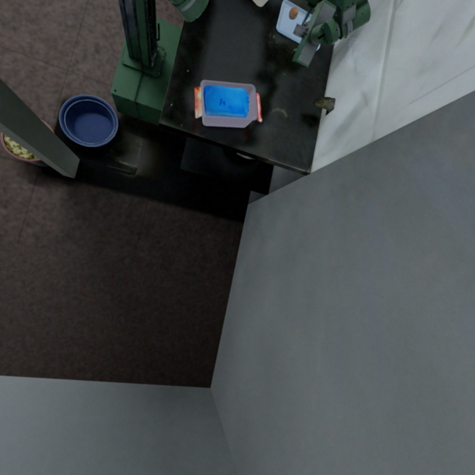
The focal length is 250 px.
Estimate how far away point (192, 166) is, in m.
1.28
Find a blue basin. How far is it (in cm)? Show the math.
Position in the image: (93, 130)
Edges: (77, 143), (100, 97)
Size in pixels = sqrt((100 - 77)**2 + (143 - 97)**2) = 51 px
Real size ~ 29.3 cm
Depth = focal length * real size / size in pixels = 250 * 29.3 / 51 = 143.6 cm
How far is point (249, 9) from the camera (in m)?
0.94
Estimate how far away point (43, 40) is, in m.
1.44
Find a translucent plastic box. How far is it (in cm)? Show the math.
Position in the image: (232, 121)
Edges: (194, 102), (260, 105)
Size in pixels = sqrt((260 - 194)**2 + (105 - 102)**2) = 66 px
Real size ~ 22.7 cm
Depth = focal length * real size / size in pixels = 250 * 22.7 / 66 = 86.0 cm
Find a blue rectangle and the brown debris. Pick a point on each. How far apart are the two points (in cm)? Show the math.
Blue rectangle: at (238, 98), depth ~ 82.6 cm
Brown debris: at (323, 104), depth ~ 93.7 cm
Difference in the image plane ~ 32.6 cm
Depth difference = 93.7 - 82.6 = 11.1 cm
Total distance = sqrt(difference in the image plane**2 + depth difference**2) = sqrt(32.6**2 + 11.1**2) = 34.4 cm
